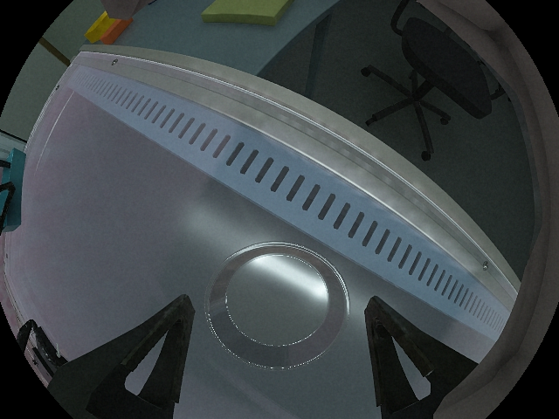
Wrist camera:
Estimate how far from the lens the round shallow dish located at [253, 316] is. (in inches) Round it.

Looks like 4 in.

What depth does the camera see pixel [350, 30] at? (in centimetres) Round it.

Estimated at 98 cm.

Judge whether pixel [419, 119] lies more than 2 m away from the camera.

Nope

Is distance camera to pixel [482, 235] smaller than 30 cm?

Yep

